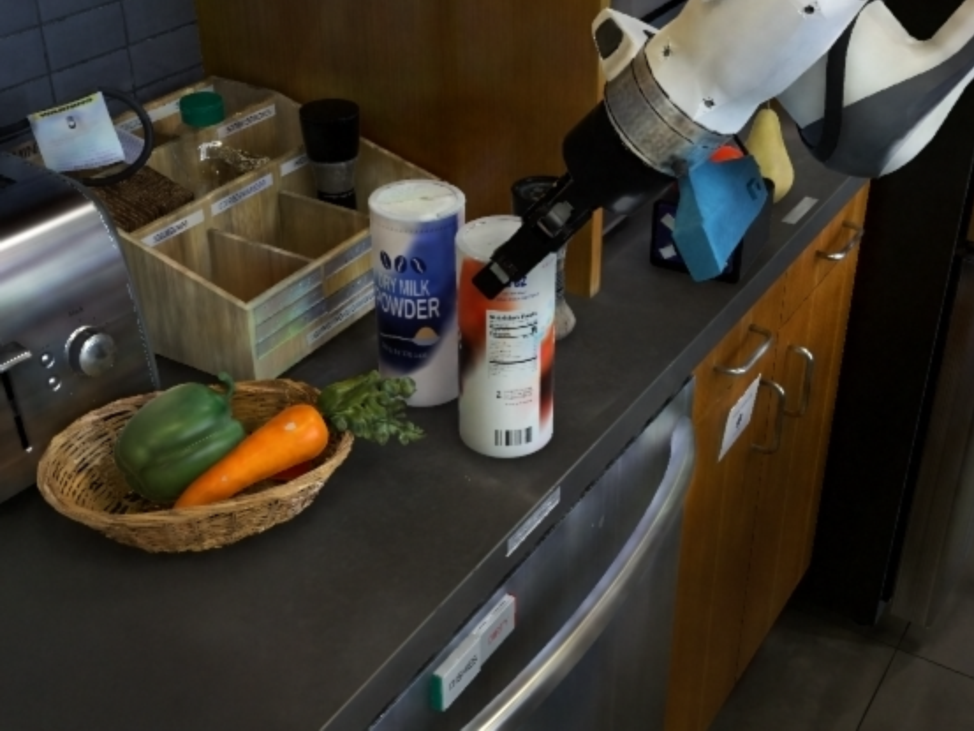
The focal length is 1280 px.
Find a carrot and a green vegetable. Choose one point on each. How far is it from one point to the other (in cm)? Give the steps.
Carrot: at (280, 451), depth ≈ 92.8 cm
Green vegetable: at (182, 443), depth ≈ 91.7 cm
Gap in the image plane ≈ 6.9 cm
Depth gap = 92.8 - 91.7 = 1.1 cm
Total distance = sqrt(gap in the image plane^2 + depth gap^2) = sqrt(6.9^2 + 1.1^2) = 7.0 cm
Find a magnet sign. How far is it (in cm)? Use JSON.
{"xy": [455, 679], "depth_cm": 90.4}
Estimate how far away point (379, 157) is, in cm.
129.7
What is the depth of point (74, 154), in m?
1.10
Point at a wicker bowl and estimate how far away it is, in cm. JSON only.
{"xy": [226, 529], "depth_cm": 89.6}
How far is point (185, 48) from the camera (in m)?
1.36
